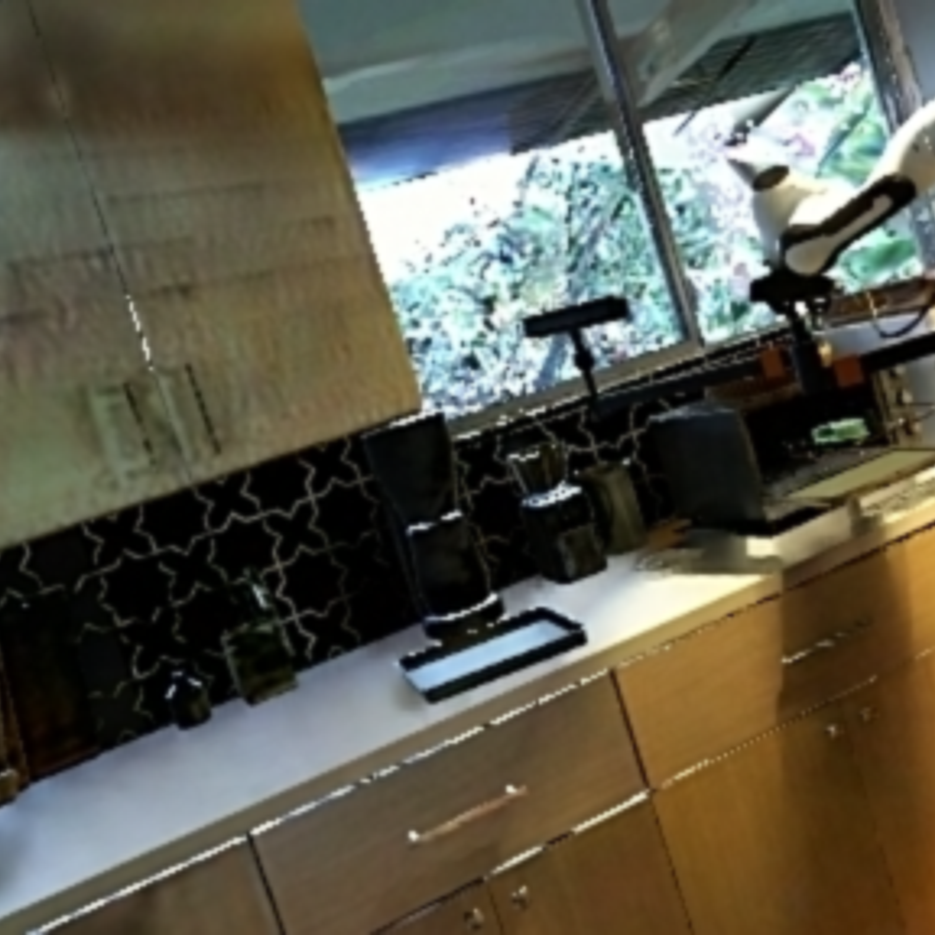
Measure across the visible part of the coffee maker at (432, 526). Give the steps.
Actual span ≈ 14.9 cm
Edge pixels: (393, 539), (463, 517)
Span in the image = sqrt((463 - 393)^2 + (539 - 517)^2) = 73 px
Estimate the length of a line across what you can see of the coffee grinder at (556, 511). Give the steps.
Actual span ≈ 29.1 cm
Edge pixels: (536, 444), (578, 580)
Span in the image = sqrt((578 - 536)^2 + (580 - 444)^2) = 142 px
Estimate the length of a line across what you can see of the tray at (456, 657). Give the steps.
Actual span ≈ 30.5 cm
Edge pixels: (409, 684), (574, 620)
Span in the image = sqrt((574 - 409)^2 + (684 - 620)^2) = 177 px
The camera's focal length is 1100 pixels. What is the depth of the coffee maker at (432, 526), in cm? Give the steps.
Distance = focal length * actual span / span in the image = 1100 * 14.9 / 73 = 224.5 cm
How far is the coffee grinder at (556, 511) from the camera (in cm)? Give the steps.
Distance = focal length * actual span / span in the image = 1100 * 29.1 / 142 = 225.4 cm
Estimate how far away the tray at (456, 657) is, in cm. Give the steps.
Distance = focal length * actual span / span in the image = 1100 * 30.5 / 177 = 189.5 cm
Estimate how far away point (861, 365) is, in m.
1.112
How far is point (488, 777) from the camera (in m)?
1.650
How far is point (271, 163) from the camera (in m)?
1.874
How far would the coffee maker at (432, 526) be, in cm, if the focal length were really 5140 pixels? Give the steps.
Distance = focal length * actual span / span in the image = 5140 * 14.9 / 73 = 1049.1 cm
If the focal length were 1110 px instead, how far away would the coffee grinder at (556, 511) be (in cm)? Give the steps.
Distance = focal length * actual span / span in the image = 1110 * 29.1 / 142 = 227.5 cm
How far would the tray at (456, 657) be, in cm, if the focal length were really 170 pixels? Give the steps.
Distance = focal length * actual span / span in the image = 170 * 30.5 / 177 = 29.3 cm
